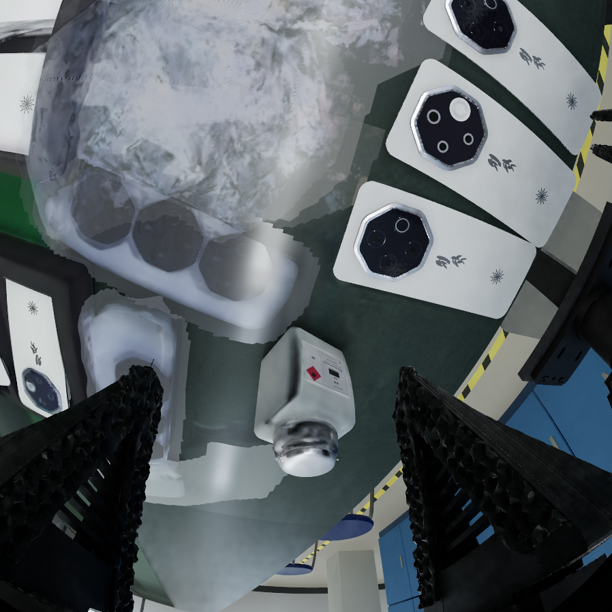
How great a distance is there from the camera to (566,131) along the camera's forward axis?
173mm

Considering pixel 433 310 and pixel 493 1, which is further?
pixel 433 310

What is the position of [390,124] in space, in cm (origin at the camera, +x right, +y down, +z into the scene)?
(5.5, -11.5, 18.0)

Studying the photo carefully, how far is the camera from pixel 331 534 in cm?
124.2

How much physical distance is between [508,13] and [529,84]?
0.055m

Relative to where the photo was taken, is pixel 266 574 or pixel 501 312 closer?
pixel 501 312

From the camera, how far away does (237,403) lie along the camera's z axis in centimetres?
30.3

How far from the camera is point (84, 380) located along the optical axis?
9.50 inches

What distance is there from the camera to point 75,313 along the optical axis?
20.7cm

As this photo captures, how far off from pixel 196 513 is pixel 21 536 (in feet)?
1.821

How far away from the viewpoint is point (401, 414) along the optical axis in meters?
0.096

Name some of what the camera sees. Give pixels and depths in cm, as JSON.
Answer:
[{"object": "white phone back cover", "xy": [498, 173], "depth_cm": 19.4}, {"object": "white bottle", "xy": [300, 356], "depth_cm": 21.7}]

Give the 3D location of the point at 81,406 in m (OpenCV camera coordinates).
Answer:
(-0.052, 0.024, 0.061)

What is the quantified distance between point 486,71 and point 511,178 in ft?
0.264

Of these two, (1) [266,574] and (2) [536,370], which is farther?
(1) [266,574]

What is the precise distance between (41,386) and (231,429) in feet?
0.694

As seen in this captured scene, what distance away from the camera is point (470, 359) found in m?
0.287

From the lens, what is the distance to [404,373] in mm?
93
